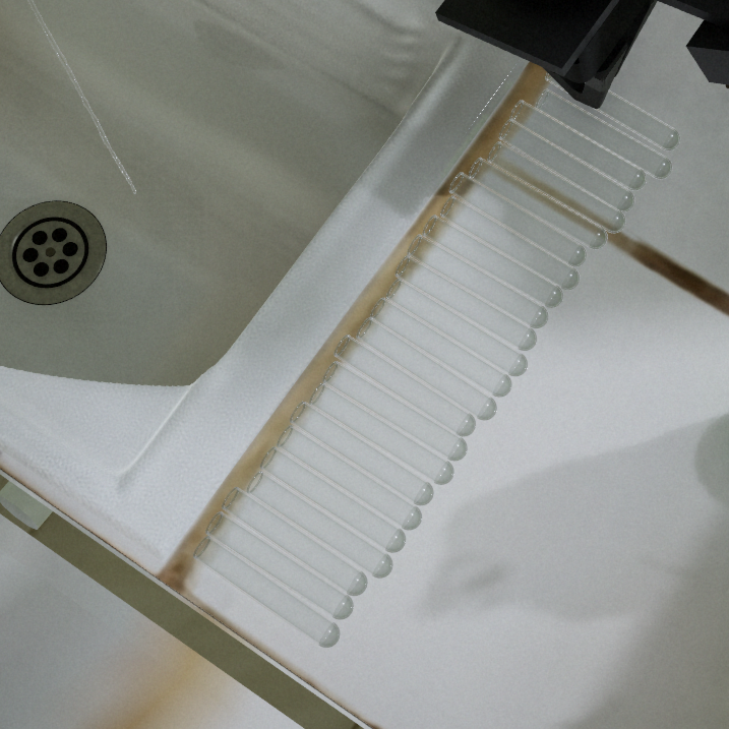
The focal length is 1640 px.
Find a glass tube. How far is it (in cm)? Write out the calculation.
Position in the image: (328, 635)
Opposite edges: (198, 545), (337, 641)
Span in pixels = √((337 - 198)² + (641 - 545)²) = 169 px
Physical span ≈ 7.3 cm
Distance from the camera = focal length · physical span / span in pixels = 1640 · 7.3 / 169 = 70.8 cm
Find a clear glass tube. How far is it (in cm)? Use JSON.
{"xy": [628, 118], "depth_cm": 77.7}
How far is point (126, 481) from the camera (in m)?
0.72
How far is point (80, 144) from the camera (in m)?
1.06
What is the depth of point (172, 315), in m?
1.01
